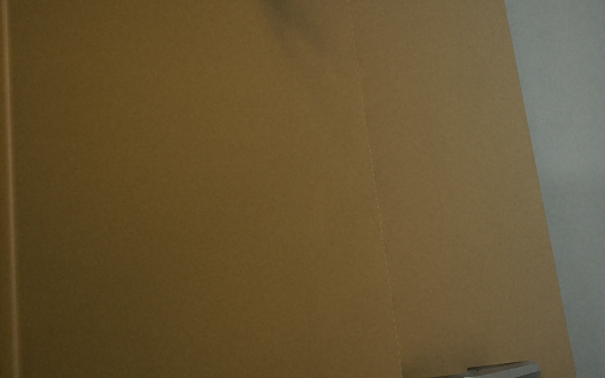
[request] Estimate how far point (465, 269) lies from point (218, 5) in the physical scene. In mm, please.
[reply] 301mm
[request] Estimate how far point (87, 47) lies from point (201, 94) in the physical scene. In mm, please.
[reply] 36mm
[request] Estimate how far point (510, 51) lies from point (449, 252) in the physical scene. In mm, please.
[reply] 409mm
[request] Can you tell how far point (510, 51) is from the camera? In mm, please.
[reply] 782mm
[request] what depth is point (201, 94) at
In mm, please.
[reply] 171mm
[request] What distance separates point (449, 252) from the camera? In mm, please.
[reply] 430mm
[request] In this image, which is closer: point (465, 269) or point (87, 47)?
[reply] Point (87, 47)
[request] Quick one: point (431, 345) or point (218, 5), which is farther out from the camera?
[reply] Point (431, 345)
